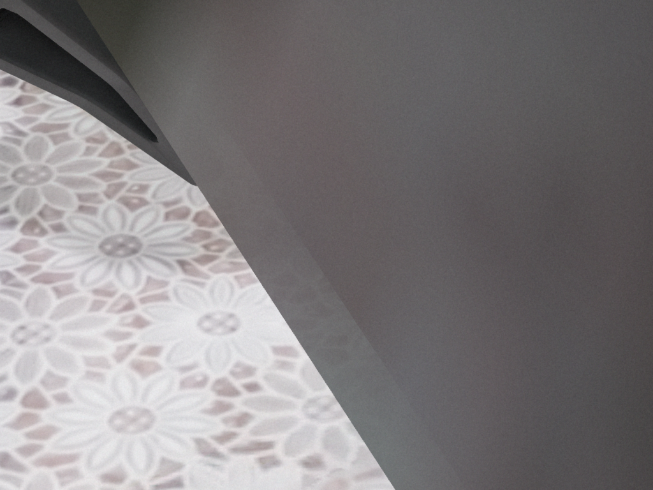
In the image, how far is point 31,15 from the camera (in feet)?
1.71

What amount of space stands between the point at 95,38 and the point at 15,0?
0.02 m

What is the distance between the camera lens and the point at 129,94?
537 mm

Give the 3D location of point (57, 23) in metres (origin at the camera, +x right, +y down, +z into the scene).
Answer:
(-0.056, -0.046, 0.519)

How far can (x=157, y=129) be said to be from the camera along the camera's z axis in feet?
1.79

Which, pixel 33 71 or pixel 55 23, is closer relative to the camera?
pixel 55 23

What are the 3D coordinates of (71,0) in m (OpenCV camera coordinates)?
(-0.053, -0.051, 0.520)

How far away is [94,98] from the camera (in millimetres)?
556

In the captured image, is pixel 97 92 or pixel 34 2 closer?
pixel 34 2

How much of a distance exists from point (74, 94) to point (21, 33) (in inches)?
0.73

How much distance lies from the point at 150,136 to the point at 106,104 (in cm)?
1.2

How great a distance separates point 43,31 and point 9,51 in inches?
1.32

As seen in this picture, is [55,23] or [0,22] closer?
[55,23]

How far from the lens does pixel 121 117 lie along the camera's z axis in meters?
0.56

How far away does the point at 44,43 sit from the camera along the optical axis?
1.837 feet

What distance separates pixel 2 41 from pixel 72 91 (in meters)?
0.02

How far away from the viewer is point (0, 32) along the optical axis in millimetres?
559

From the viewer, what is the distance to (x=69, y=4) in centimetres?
51.9

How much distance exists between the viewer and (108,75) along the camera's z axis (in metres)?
0.53

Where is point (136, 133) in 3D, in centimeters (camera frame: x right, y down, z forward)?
(-4.2, -2.5, 55.5)
